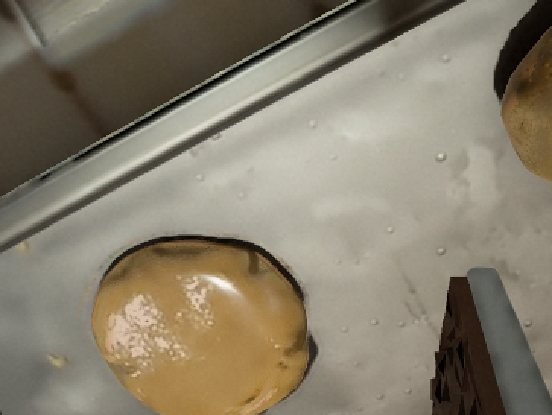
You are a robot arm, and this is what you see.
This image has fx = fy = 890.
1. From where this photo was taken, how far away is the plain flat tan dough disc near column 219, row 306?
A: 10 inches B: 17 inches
A: 10 inches
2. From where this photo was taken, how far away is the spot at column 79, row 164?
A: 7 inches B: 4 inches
A: 7 inches
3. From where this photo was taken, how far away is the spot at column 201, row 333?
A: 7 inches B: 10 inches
B: 10 inches
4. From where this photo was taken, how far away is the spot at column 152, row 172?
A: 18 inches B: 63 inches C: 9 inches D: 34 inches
C: 9 inches
